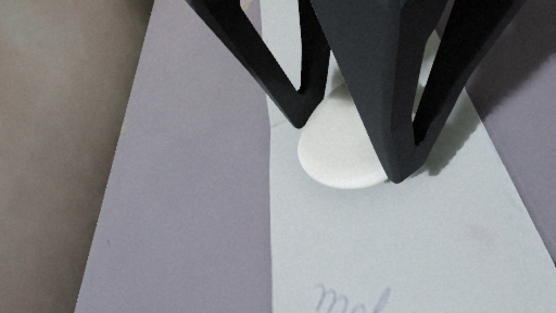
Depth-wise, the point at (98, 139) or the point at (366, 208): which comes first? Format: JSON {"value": "point at (366, 208)"}
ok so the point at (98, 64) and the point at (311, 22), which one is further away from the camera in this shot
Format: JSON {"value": "point at (98, 64)"}
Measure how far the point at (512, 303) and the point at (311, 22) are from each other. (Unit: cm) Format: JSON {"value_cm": 12.2}
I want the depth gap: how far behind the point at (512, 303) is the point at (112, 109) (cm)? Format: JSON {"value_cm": 32.3}
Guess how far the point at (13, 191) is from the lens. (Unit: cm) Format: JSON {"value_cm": 30.6}
